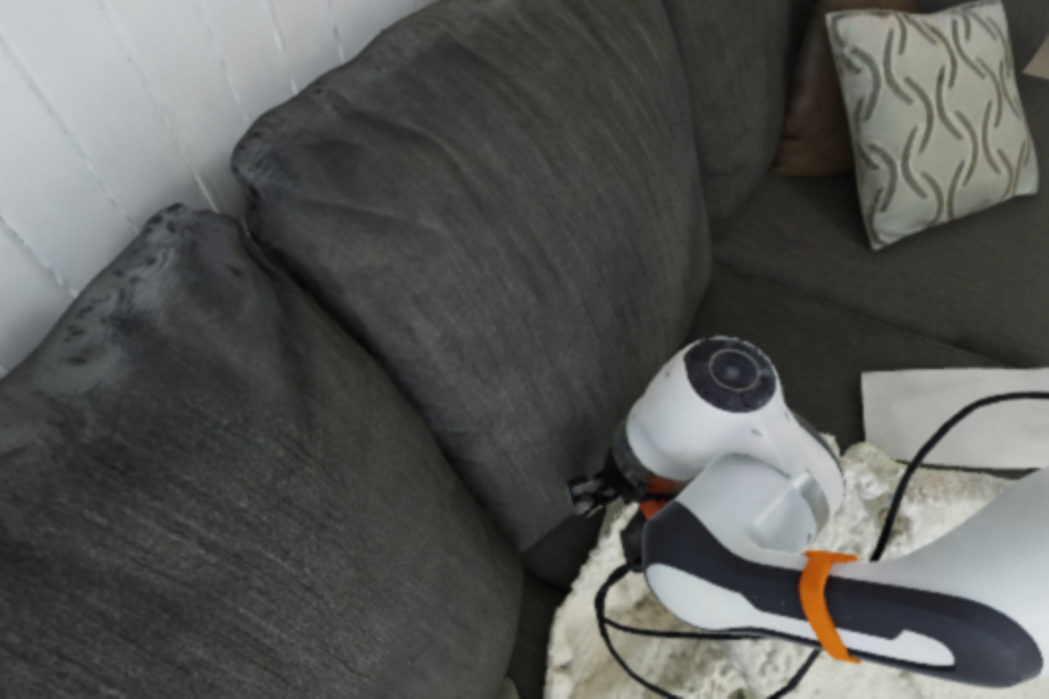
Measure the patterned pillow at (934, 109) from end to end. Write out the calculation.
Real size: about 33.7 cm
Edge pixels: (916, 14), (955, 218)
Size in pixels = sqrt((955 - 916)^2 + (218 - 14)^2) = 208 px
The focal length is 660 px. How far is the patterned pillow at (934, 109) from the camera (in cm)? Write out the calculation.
Depth = focal length * real size / size in pixels = 660 * 33.7 / 208 = 106.9 cm
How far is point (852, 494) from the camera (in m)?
0.657
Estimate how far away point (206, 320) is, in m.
0.441
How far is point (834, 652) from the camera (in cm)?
40.1
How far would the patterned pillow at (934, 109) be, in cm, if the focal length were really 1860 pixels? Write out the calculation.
Depth = focal length * real size / size in pixels = 1860 * 33.7 / 208 = 301.4 cm
